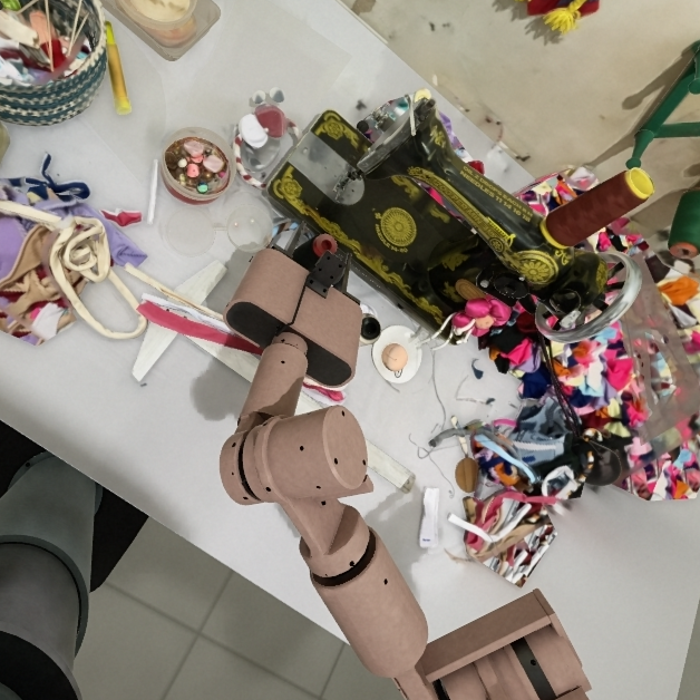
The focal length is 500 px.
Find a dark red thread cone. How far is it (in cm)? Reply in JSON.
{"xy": [595, 200], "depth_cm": 55.0}
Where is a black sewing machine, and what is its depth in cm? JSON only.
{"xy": [400, 243], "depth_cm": 77.3}
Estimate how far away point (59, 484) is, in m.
0.864
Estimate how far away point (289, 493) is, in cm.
36.4
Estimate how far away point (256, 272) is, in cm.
52.4
